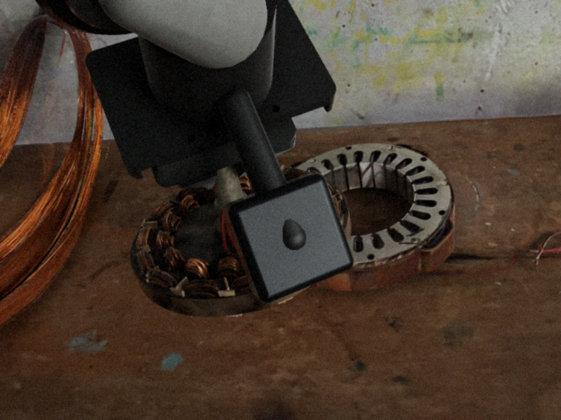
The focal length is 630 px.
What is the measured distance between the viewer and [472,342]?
15.58 inches

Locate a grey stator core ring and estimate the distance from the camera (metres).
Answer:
(434,204), 0.466 metres

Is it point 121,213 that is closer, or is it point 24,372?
point 24,372

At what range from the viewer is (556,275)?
0.429 meters

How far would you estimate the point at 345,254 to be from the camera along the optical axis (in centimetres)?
25.2

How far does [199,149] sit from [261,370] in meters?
0.186

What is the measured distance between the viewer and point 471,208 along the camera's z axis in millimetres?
496

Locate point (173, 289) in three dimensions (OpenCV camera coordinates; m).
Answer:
(-0.059, 0.044, 0.343)

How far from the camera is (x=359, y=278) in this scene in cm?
43.6

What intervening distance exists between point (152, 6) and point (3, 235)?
1.540ft

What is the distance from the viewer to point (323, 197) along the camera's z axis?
9.80 inches

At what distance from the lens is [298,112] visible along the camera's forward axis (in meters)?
0.286

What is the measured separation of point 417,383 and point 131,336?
8.03 inches

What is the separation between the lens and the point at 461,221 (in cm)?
48.8

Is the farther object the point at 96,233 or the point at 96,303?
the point at 96,233

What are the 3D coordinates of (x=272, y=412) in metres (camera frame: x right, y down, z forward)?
(-0.005, 0.123, 0.381)

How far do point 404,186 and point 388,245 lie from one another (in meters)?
0.080

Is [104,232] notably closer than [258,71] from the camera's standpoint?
No
